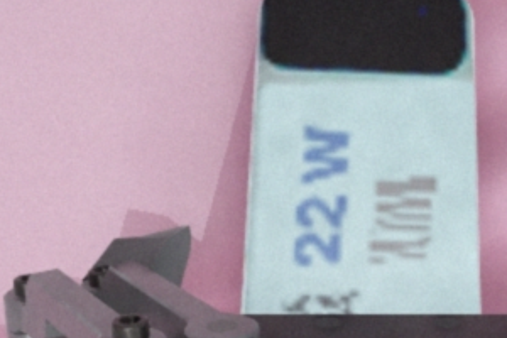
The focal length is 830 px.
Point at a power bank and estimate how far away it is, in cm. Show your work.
Pixel: (327, 81)
Endpoints: (250, 147), (476, 147)
Size in the image = 476 - 250 = 226 px
Real size ~ 6.7 cm
Depth = focal length * real size / size in the image = 830 * 6.7 / 226 = 24.6 cm
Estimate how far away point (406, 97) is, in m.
0.251
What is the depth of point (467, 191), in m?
0.244
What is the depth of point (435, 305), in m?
0.234
